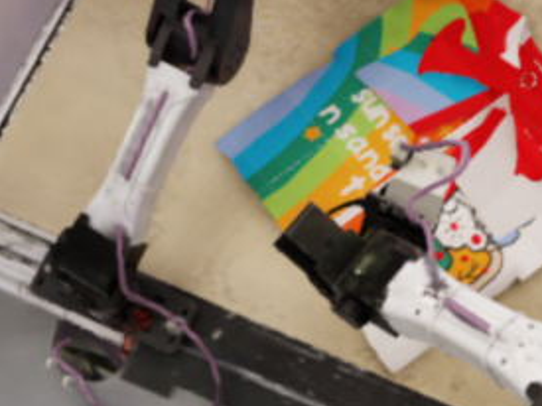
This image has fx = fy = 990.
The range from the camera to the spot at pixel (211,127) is 1.28 m.
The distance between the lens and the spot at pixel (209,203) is 1.24 m.
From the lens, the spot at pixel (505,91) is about 1.21 m away.
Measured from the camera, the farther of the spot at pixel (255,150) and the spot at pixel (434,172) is the spot at pixel (255,150).
